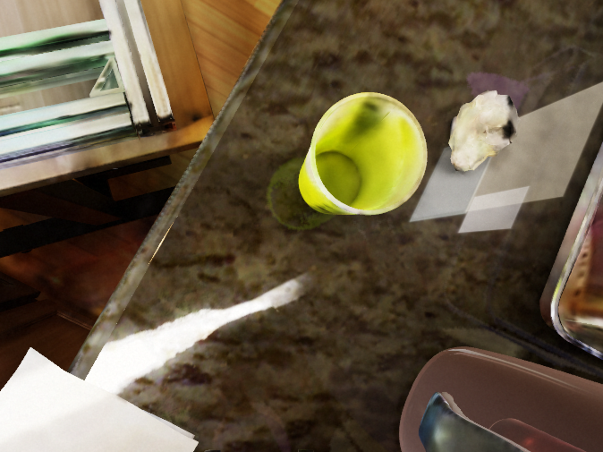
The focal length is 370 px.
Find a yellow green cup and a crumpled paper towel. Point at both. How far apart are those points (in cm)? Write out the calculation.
Yellow green cup: pixel (352, 146), depth: about 30.8 cm
Crumpled paper towel: pixel (474, 136), depth: about 31.3 cm
Gap across the image: about 10.6 cm
Depth gap = 31.3 - 30.8 = 0.5 cm
Straight-line distance = sqrt(gap across the image^2 + depth gap^2) = sqrt(10.6^2 + 0.5^2) = 10.6 cm
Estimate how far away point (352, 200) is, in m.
0.323
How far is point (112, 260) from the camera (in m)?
1.160
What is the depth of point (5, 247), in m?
1.008
